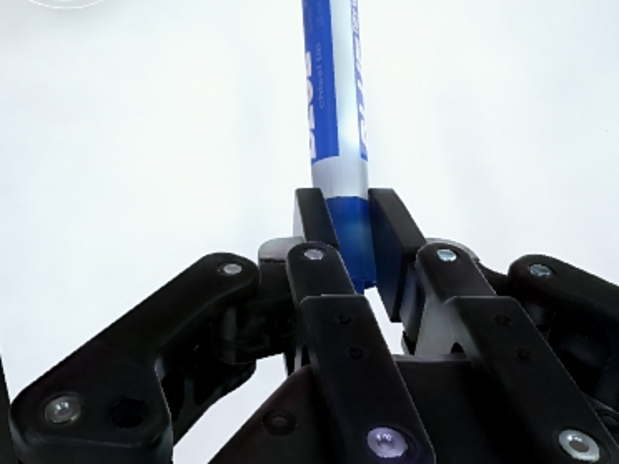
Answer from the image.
**am i right that the surface at (373, 17) is further from camera than the surface at (313, 195)**
yep

**Figure out whether the surface at (440, 276) or the surface at (198, 246) is nearer the camera.**
The surface at (440, 276) is nearer.

**Distance from the surface at (408, 195) to the surface at (440, 276)?**
That's roughly 19.0 cm.

**How far away from the viewer does the surface at (138, 95) sit?**
Maybe 29.1 cm.

